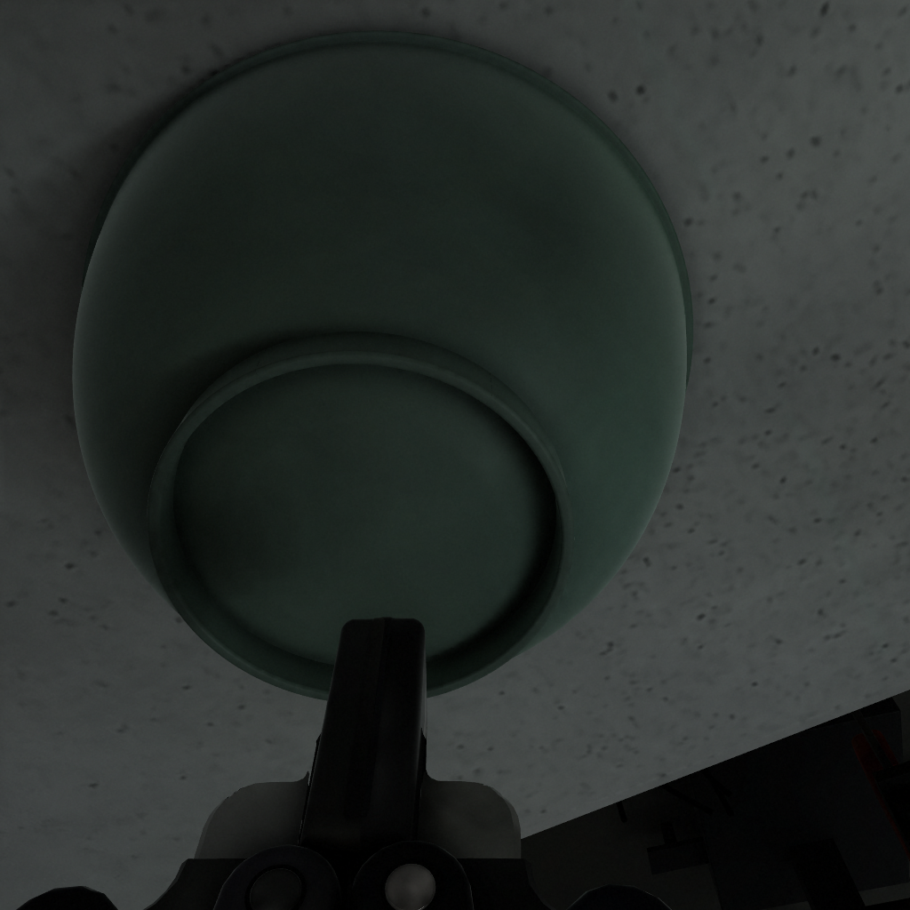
Q: The spot at (778, 687): nearer than 100 mm to the end effector's fingertips?
A: No
Q: The spot at (131, 620): nearer than 300 mm to the end effector's fingertips?
A: Yes
Q: The spot at (428, 435): nearer than 64 mm to the end effector's fingertips?
A: Yes
